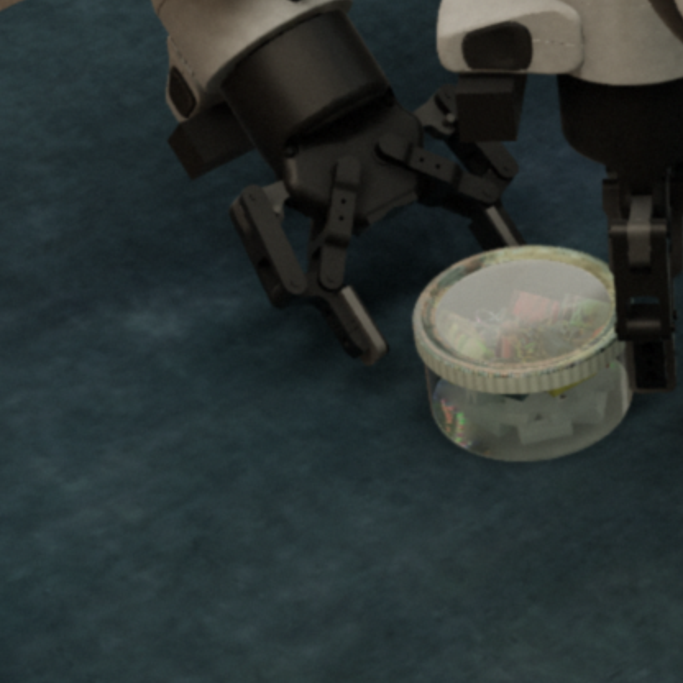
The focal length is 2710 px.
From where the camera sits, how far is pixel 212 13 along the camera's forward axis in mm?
1335

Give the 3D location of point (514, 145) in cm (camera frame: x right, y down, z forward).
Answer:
(9.7, -11.0, 151.6)

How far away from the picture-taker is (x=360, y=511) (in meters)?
1.278

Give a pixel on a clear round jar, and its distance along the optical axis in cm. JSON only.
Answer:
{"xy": [555, 432], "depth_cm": 127.9}

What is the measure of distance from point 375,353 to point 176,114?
19.1 centimetres

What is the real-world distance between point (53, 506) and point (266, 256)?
157 mm

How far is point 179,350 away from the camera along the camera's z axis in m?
1.400

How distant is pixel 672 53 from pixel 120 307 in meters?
0.399

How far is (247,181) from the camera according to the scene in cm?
152.1

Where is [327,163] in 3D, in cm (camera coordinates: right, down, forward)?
(-0.7, -8.9, 134.7)

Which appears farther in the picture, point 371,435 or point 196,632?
point 371,435

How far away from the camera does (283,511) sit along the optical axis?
128.5cm

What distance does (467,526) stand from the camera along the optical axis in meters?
1.259

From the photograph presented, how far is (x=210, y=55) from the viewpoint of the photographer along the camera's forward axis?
1.342 m

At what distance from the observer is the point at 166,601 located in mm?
1245

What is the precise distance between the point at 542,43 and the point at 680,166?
0.376ft
